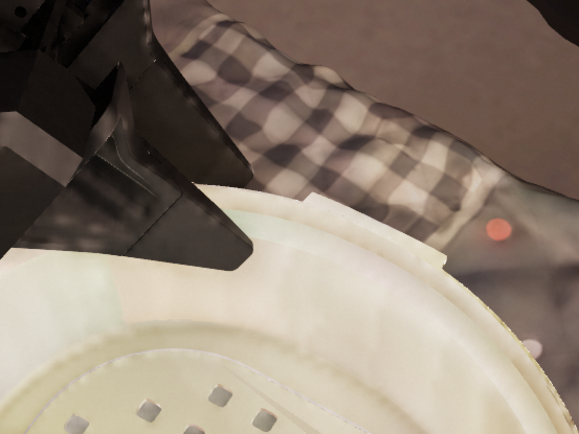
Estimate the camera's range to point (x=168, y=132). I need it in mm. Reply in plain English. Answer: Point (x=168, y=132) sits about 389 mm away.
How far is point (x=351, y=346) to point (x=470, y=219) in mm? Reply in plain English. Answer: ~75 mm
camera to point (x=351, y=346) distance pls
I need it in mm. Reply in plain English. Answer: Point (x=351, y=346) sits about 380 mm away.
